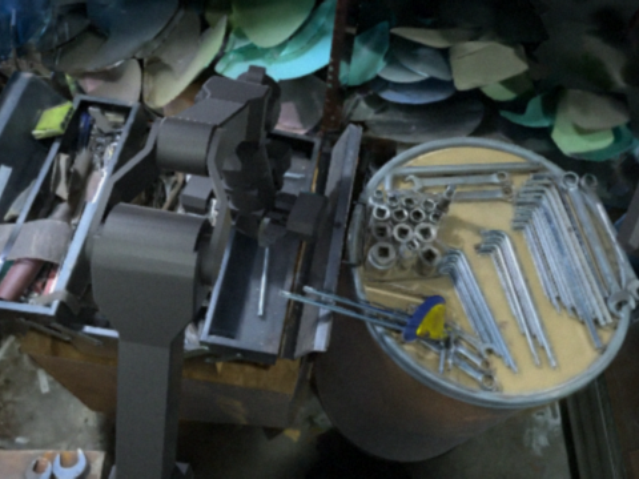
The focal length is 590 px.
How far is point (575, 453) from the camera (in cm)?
124.3
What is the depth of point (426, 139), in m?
1.029
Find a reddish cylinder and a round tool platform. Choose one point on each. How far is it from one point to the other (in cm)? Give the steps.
Reddish cylinder: pixel (7, 293), depth ~ 73.7 cm
Round tool platform: pixel (531, 377), depth ~ 74.0 cm
Difference in the image plane ~ 66.8 cm
Depth difference = 74.0 - 73.7 = 0.3 cm
Distance = sqrt(difference in the image plane**2 + depth difference**2) = sqrt(66.8**2 + 0.3**2) = 66.8 cm
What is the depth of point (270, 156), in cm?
73.6
